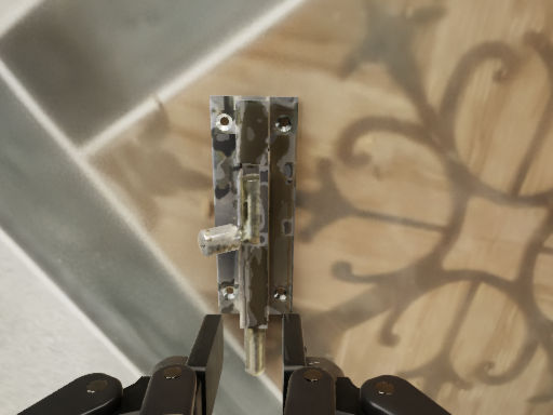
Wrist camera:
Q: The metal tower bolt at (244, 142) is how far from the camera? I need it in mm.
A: Roughly 156 mm from the viewpoint.
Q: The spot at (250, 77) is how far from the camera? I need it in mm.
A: Roughly 161 mm from the viewpoint.
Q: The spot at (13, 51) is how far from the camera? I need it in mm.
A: Roughly 158 mm from the viewpoint.
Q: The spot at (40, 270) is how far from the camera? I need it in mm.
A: Roughly 192 mm from the viewpoint.
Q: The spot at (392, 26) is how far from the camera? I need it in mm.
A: Roughly 154 mm from the viewpoint.
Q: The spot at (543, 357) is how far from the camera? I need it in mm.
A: Roughly 205 mm from the viewpoint.
